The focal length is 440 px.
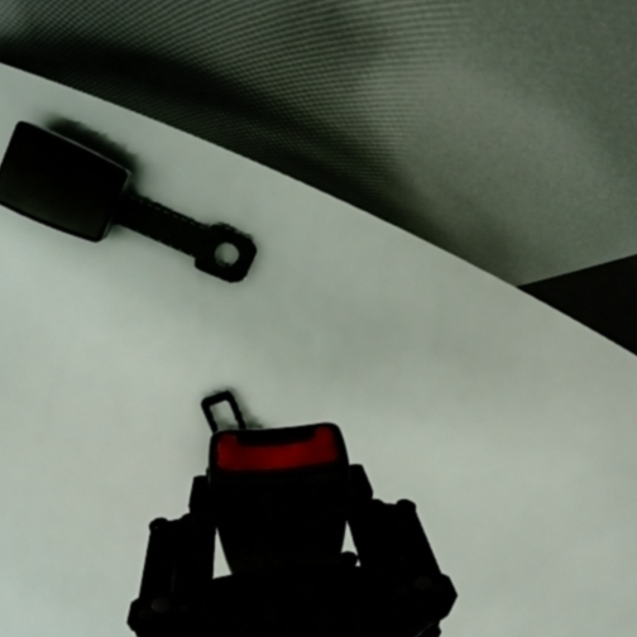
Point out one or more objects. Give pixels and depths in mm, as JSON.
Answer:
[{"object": "black seat belt buckle", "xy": [85, 180], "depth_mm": 203}]

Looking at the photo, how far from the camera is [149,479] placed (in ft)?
0.922

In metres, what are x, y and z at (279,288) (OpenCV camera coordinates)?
(-0.023, -0.018, 0.262)

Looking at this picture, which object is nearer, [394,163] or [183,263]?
[183,263]

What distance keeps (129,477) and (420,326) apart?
0.727ft

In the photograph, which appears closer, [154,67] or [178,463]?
[154,67]

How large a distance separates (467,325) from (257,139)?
7.84 inches

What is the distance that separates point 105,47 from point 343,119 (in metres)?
0.164

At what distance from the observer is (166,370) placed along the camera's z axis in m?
0.264

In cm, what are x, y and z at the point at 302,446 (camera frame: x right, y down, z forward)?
(-0.5, 4.7, 15.8)

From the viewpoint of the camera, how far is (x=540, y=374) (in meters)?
0.311

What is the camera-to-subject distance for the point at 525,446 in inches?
12.86

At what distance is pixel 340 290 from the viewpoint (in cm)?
26.9

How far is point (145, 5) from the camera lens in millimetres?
189

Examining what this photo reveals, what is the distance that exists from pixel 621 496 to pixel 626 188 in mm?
359

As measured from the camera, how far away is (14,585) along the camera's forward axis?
293 millimetres

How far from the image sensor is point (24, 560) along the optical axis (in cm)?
28.7
